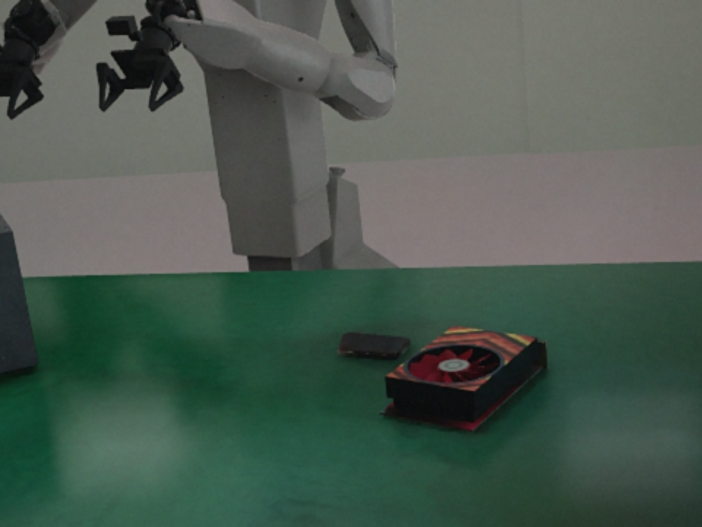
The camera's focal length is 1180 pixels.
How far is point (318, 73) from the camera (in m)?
2.146
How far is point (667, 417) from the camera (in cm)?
114.2
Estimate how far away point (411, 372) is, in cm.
122.8
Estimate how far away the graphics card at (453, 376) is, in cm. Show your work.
Actual span ≈ 13.8 cm
Endpoints: (395, 369), (522, 386)
Span in pixels = √((522 - 395)² + (386 - 369)²) = 128 px
Depth = focal length · actual span / span in pixels = 1180 · 13.8 / 128 = 127.2 cm
